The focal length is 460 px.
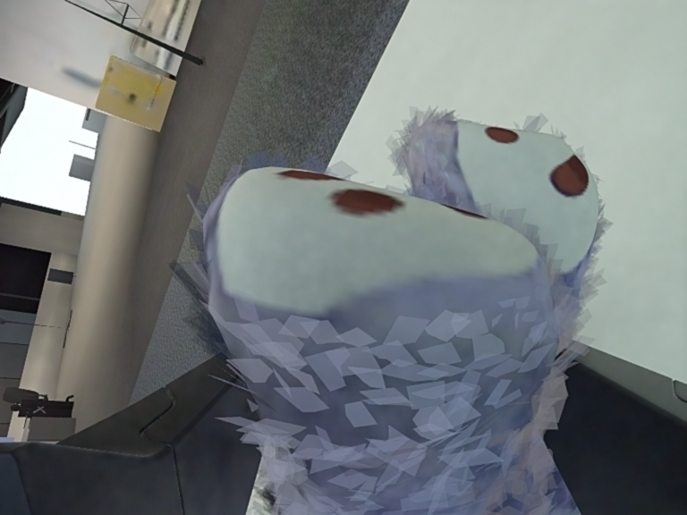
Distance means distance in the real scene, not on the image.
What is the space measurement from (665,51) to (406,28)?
0.282m

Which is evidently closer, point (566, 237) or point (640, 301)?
point (566, 237)

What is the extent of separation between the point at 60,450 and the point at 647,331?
0.267 m

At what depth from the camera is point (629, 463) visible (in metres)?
0.069

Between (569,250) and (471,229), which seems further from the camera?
(569,250)

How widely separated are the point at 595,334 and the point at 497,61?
22.5cm

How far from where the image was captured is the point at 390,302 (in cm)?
6.1

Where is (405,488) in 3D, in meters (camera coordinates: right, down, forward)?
(0.011, 0.040, 0.079)

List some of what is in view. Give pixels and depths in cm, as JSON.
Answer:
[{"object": "purple rabbit doll", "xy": [360, 288], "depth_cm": 6.1}]

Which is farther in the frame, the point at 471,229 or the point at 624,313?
the point at 624,313

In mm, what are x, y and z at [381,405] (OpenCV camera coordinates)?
(5, 21, 64)

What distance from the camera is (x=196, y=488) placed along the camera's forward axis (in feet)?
0.207

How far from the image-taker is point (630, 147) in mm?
263

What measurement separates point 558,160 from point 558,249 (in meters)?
0.026

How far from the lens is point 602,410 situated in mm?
75

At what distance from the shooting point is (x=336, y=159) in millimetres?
549

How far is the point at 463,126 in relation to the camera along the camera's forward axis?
0.121 m

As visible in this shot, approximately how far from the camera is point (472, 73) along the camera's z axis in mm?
385
